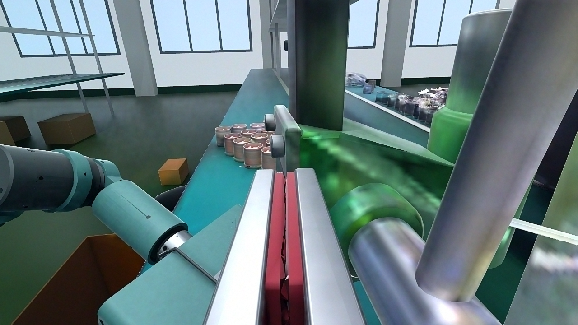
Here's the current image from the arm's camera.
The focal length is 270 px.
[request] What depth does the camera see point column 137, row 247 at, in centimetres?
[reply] 24.3cm
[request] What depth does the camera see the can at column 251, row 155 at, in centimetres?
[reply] 75.4cm
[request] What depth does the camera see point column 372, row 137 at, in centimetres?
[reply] 13.2cm
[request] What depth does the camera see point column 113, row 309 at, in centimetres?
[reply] 18.2cm
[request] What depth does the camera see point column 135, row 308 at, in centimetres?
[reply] 18.6cm
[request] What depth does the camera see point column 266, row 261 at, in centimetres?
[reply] 4.0cm
